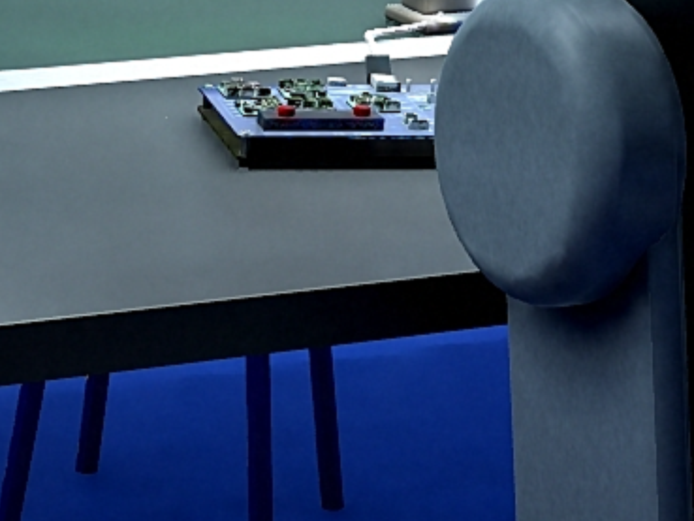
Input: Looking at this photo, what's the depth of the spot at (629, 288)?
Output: Approximately 1.74 metres.
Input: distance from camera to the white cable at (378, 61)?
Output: About 2.17 metres from the camera.
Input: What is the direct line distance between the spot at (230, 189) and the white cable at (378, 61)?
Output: roughly 0.19 metres
